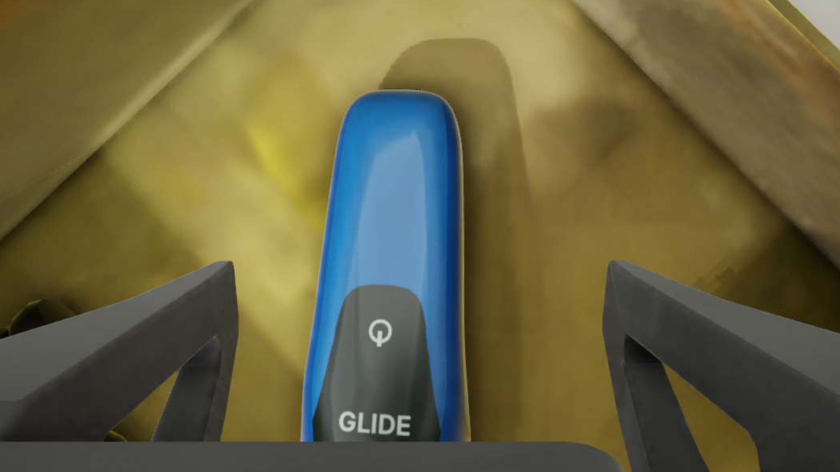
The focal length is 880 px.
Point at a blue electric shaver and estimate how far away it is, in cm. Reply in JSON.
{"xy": [414, 265], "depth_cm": 25.1}
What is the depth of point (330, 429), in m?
0.243
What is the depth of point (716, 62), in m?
0.224
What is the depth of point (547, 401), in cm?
28.0
